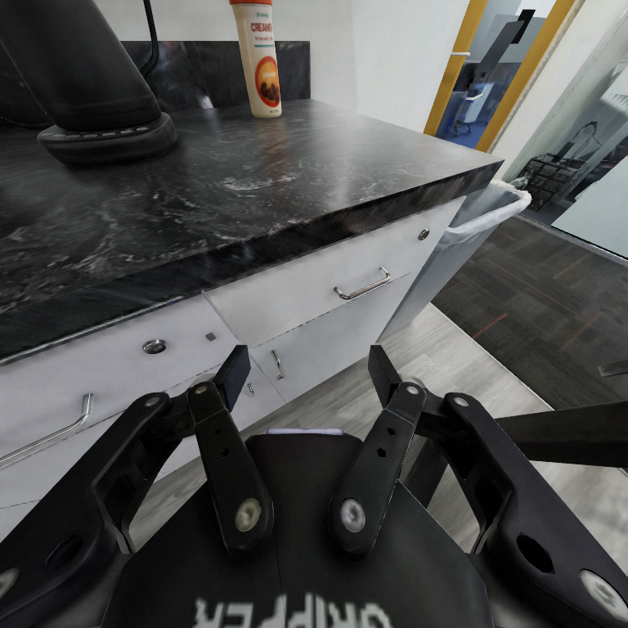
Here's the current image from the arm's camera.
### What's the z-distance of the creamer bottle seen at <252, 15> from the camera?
approximately 31.8 centimeters

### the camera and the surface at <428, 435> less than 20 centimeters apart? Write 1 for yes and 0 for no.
1

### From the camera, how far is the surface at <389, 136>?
approximately 34.7 centimeters

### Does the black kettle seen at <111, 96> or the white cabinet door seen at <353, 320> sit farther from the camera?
the white cabinet door

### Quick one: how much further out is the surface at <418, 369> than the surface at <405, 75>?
approximately 30.0 centimeters

